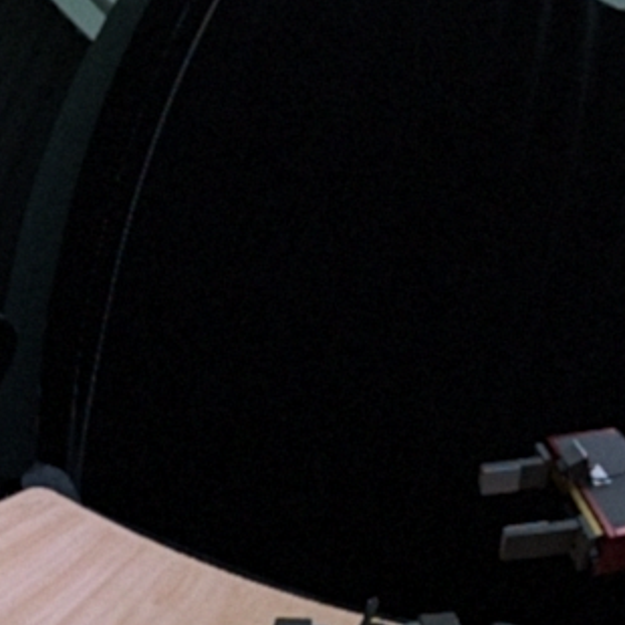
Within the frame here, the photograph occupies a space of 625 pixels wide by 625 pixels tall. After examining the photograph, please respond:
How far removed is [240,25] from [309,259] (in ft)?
2.404

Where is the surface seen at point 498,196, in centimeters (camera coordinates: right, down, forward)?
(44.8, -29.5, 96.1)

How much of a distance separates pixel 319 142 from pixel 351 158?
0.297 feet

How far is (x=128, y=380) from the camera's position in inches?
42.98

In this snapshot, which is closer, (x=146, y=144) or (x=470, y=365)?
(x=470, y=365)

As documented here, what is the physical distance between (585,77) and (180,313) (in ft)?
4.306

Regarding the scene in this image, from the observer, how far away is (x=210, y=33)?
1024 millimetres

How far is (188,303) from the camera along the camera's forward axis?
3.486 ft

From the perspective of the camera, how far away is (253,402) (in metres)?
1.049

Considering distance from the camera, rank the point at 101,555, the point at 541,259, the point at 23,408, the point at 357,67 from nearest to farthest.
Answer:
1. the point at 101,555
2. the point at 541,259
3. the point at 357,67
4. the point at 23,408

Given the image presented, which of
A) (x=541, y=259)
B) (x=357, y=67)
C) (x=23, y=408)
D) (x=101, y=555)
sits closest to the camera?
(x=101, y=555)

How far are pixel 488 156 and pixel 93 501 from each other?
146.5 centimetres

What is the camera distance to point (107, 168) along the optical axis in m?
1.152

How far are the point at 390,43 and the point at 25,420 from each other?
4.983 ft

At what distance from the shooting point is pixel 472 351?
0.994m

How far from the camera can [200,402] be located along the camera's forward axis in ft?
3.607

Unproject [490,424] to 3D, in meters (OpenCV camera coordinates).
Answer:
(0.434, 0.264, 0.954)

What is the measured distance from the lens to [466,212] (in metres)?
1.005

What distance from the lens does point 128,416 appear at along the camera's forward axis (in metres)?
1.089

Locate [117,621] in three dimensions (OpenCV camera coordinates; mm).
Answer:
(-146, 214, 228)

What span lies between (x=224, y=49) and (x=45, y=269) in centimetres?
79.3

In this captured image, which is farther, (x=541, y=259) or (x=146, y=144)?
(x=146, y=144)
